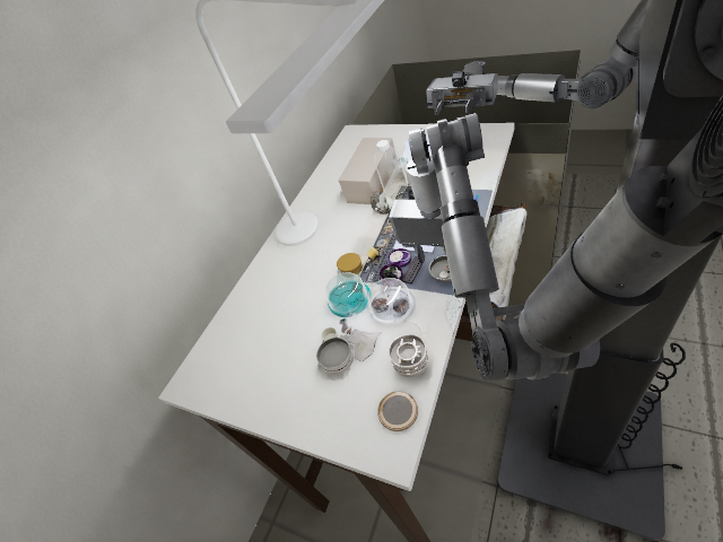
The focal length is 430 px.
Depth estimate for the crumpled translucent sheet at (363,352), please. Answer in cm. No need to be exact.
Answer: The estimated depth of the crumpled translucent sheet at (363,352) from the camera is 83 centimetres.
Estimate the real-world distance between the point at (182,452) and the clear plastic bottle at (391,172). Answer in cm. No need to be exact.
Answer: Between the point at (182,452) and the clear plastic bottle at (391,172), the distance is 97 centimetres.
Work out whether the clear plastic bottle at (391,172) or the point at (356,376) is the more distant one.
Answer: From the camera's viewpoint, the farther of the clear plastic bottle at (391,172) and the point at (356,376) is the clear plastic bottle at (391,172).
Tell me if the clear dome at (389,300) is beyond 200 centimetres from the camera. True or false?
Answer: False
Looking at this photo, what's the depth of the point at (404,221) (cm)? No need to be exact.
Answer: The range from the camera to the point at (404,221) is 78 centimetres.
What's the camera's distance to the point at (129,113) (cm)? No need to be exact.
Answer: The distance between the lens and the point at (129,113) is 94 centimetres.
